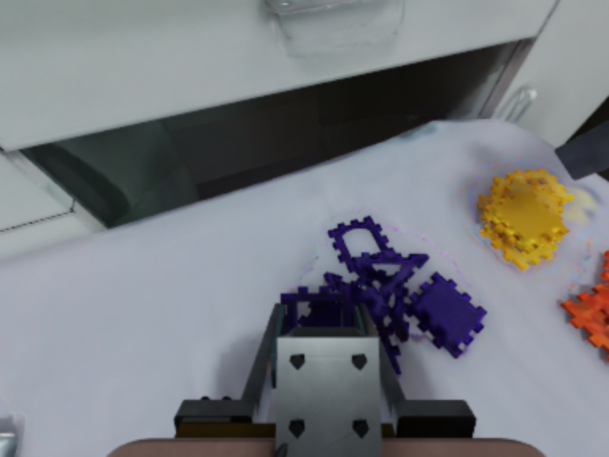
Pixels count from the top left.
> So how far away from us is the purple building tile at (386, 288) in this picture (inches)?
8.1
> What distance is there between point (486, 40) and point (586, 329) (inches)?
10.9
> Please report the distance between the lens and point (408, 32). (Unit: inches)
8.7
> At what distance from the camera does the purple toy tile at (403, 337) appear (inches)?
7.4
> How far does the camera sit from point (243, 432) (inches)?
3.4
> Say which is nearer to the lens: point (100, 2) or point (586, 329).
point (100, 2)
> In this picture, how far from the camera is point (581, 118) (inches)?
18.1
